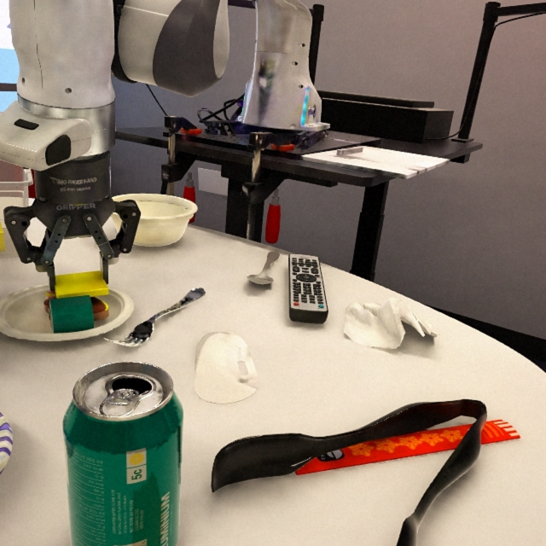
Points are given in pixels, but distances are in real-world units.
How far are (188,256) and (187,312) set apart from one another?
0.664ft

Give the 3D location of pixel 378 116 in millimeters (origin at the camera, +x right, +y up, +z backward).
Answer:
(302, 448, -1465)

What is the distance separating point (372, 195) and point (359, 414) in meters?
1.339

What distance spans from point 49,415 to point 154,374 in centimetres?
19.1

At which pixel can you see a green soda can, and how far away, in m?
(112, 496), 0.270 m

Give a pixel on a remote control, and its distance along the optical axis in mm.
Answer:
(303, 304), 646 mm

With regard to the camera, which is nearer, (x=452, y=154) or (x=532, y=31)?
(x=452, y=154)

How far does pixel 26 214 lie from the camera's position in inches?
21.23

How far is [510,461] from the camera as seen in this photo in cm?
43.9

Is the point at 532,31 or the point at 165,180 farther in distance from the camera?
the point at 532,31

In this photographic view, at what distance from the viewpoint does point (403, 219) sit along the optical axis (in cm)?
232.1

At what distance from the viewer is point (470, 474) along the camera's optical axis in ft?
1.378

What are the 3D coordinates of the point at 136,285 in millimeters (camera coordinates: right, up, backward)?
(-187, -17, -704)

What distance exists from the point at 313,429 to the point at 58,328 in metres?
0.282

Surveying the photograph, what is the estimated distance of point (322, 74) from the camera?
2326mm

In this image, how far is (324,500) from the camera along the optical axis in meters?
0.380

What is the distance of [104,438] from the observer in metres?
0.260

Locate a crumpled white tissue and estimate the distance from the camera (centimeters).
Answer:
(384, 324), 63.8 centimeters

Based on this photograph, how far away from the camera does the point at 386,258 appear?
7.912 feet

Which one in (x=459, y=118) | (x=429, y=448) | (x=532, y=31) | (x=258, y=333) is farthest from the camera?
(x=459, y=118)
